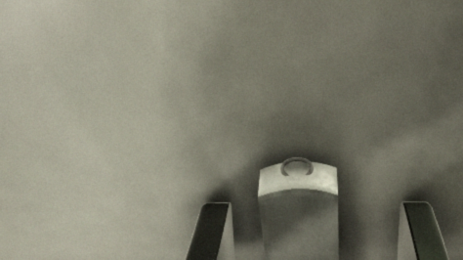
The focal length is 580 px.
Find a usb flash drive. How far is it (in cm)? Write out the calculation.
Location: (297, 232)
Edge pixels: (258, 209), (337, 208)
Apparent size = √((337 − 258)² + (209 − 208)²) = 79 px
Real size ≈ 1.7 cm
Distance from the camera = focal length × real size ÷ apparent size = 580 × 1.7 ÷ 79 = 12.5 cm
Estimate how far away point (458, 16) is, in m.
0.11
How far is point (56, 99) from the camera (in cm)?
11.9
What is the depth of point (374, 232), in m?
0.14
